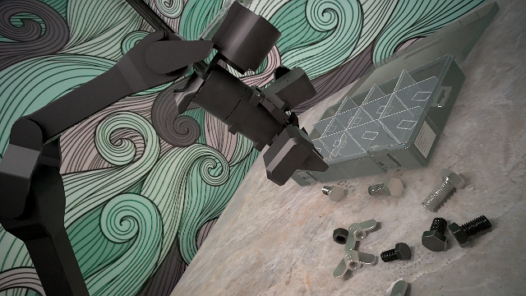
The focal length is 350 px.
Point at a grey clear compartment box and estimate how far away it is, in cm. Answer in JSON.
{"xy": [419, 85], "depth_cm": 52.3}
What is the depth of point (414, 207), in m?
0.43
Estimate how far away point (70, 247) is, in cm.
49.1
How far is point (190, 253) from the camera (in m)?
0.94
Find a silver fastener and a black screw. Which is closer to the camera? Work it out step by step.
Silver fastener: pixel (355, 228), depth ≈ 45.1 cm
Black screw: pixel (473, 228), depth ≈ 32.8 cm
Compare the depths: 32.8 < 45.1
Answer: black screw
